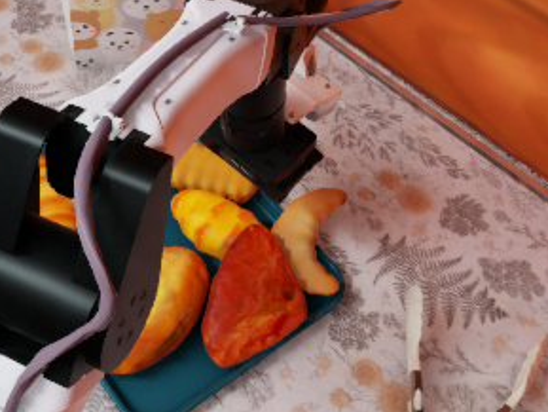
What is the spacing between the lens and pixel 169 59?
0.45 meters

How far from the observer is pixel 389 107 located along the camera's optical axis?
1.02 meters

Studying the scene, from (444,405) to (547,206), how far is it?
297 mm

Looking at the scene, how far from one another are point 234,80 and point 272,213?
40.0cm

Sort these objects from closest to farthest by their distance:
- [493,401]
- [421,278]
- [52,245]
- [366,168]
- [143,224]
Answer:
1. [143,224]
2. [52,245]
3. [493,401]
4. [421,278]
5. [366,168]

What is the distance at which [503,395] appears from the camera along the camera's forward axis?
2.621 ft

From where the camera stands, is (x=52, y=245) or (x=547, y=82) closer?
(x=52, y=245)

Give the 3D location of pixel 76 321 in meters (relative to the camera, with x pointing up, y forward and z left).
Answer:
(-0.058, 0.399, 0.100)

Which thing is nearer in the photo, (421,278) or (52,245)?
(52,245)

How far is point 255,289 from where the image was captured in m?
0.79

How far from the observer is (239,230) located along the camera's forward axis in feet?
2.73

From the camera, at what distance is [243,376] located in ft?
2.58

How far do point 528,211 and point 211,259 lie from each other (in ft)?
1.25

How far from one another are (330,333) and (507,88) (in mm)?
389

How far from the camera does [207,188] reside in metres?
0.87

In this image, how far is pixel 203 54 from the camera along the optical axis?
0.48m

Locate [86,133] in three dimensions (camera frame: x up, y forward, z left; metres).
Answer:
(0.038, 0.405, 0.098)

